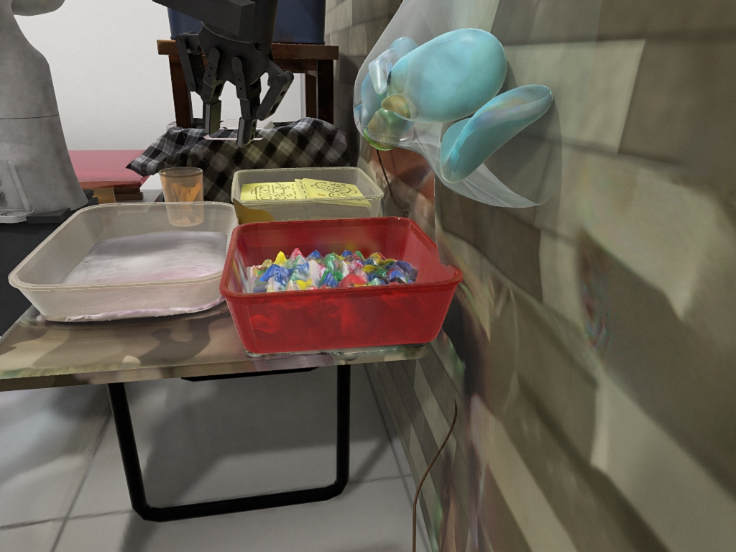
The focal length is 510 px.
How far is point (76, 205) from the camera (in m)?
0.80
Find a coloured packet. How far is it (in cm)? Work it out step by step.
Position in the image: (384, 270)
Endpoints: (347, 267), (403, 269)
Span in the image = √((403 − 347)² + (269 − 267)²) = 56 px
Physical span ≈ 5.8 cm
Depth = focal length × physical span / span in the image = 510 × 5.8 / 56 = 52.8 cm
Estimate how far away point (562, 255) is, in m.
0.27
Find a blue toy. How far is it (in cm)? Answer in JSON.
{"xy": [485, 81], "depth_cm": 25.8}
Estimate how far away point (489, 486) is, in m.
0.39
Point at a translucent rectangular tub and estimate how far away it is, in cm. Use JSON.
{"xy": [62, 249], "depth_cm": 56.0}
